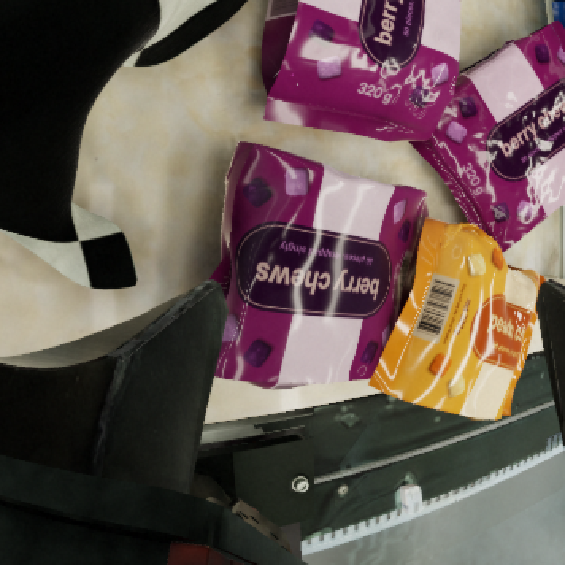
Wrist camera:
What is the direct line distance between the purple candy bag seen at <326, 24> and the spot at <492, 226> (cm)? Just the number.

21.0

What is the direct line distance between the spot at <337, 97> and the orange candy bag seen at <435, 361> (cm)? Just the number.

18.5

What is the direct line distance between the spot at <230, 468> and the spot at <505, 332> (cm)? Just the number.

21.5

What is the direct line distance between the spot at <99, 265> and the spot at <492, 472> (cm)? Just the number.

41.4

Estimate depth: the purple candy bag seen at <326, 24>. (in cm) Just the number.

28.7

